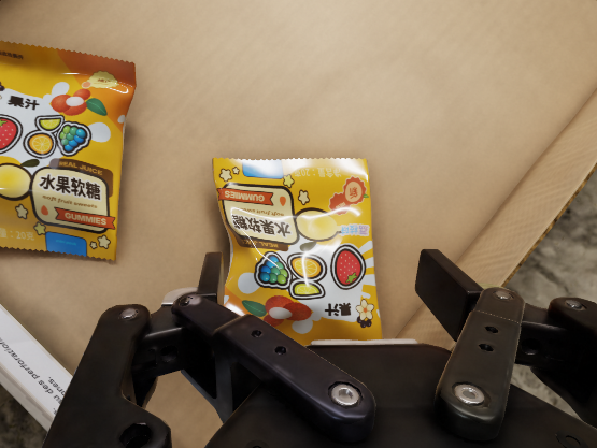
- depth to point (200, 193) (centimeters): 20
- measured distance point (223, 194) to point (147, 154) (centimeters): 6
- depth to point (204, 370) (centimeters): 11
- point (529, 35) depth estimate (centimeters): 24
- viewer distance to point (380, 327) (centimeters): 19
- point (147, 154) depth estimate (centimeters): 20
- point (223, 194) depth (centimeters): 19
